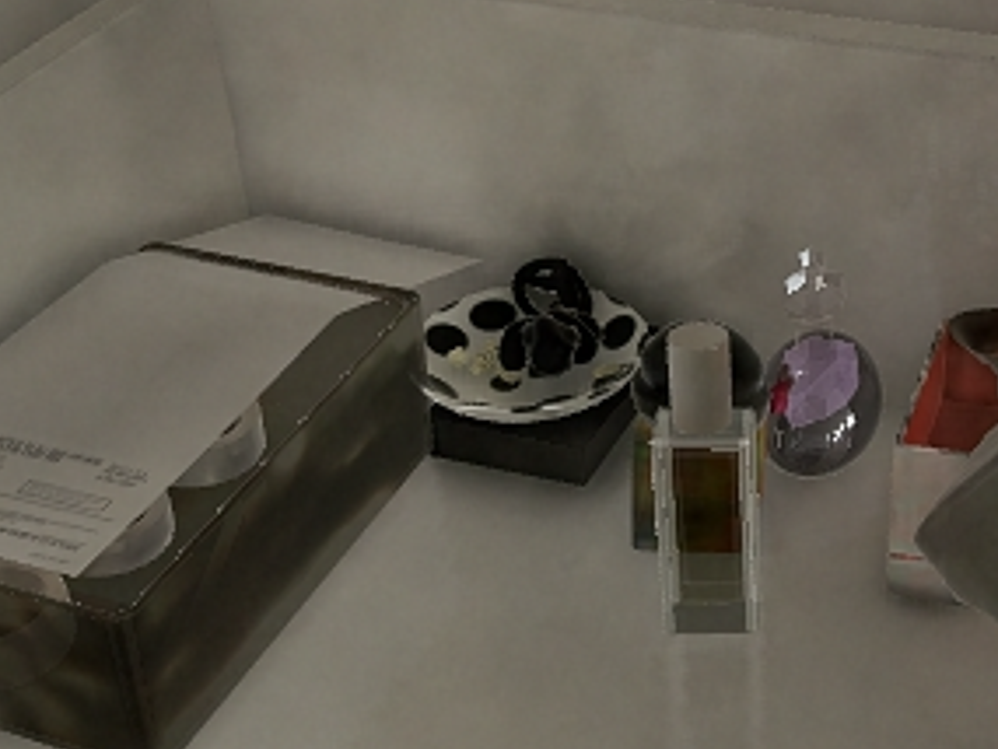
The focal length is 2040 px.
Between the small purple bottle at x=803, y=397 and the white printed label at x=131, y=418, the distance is 0.243 metres.
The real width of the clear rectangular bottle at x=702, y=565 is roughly 0.035 metres.
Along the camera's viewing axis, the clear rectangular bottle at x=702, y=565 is 0.685 metres out.
